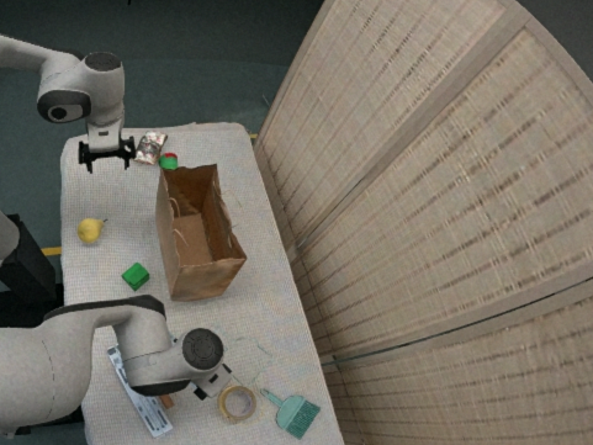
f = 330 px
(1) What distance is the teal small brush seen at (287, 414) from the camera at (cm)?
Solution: 86.1
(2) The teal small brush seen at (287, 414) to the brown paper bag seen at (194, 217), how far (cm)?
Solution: 69.1
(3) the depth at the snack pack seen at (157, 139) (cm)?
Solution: 111.9
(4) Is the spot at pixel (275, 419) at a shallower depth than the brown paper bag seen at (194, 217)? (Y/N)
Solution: Y
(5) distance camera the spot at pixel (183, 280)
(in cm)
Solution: 76.2
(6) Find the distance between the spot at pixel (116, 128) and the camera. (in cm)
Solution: 59.7
